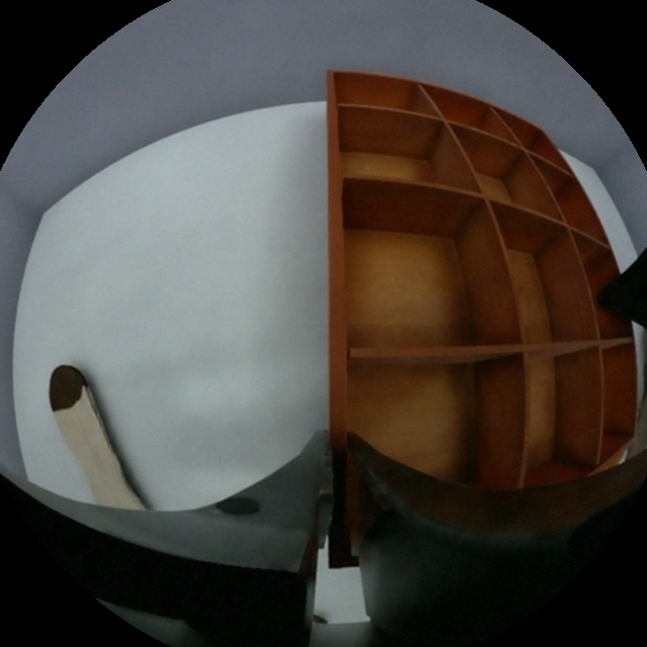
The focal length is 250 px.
Q: How far are the point at (518, 322) and the point at (378, 418) from each other, in centimetres?
A: 8.4 cm.
Q: Depth reading at the point at (136, 211), in centimetres?
A: 17.5 cm.
Q: Camera distance of the point at (518, 322), in centimetres?
A: 8.7 cm.
Q: If I'm looking through this camera, how far away is the point at (403, 319), in centimetres?
A: 13.2 cm.
Q: How far away does the point at (533, 173) sit from the point where this was shot, in centimetres?
A: 12.2 cm.
Q: I'd like the distance from the camera to the point at (378, 418). [centimetres]
A: 12.0 cm.
